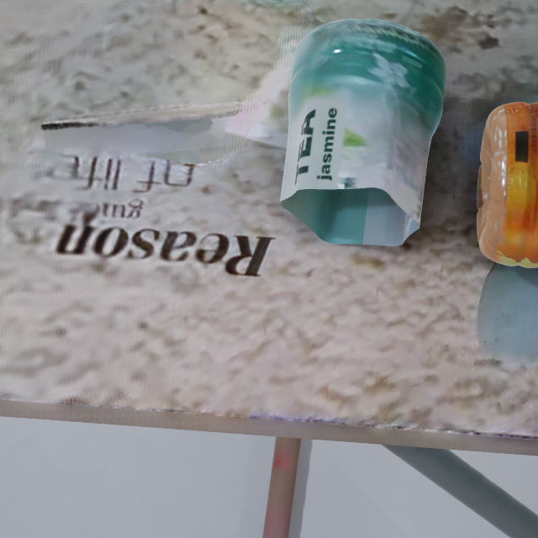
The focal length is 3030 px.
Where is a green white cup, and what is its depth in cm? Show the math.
Position in the image: (360, 142)
Edge pixels: (349, 243), (374, 19)
Size in pixels = sqrt((374 - 349)**2 + (243 - 19)**2) = 225 px
True size ~ 9.6 cm
Distance = focal length * true size / size in pixels = 3030 * 9.6 / 225 = 129.3 cm
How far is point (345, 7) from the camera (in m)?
1.34
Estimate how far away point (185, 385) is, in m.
1.25
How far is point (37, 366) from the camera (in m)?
1.26
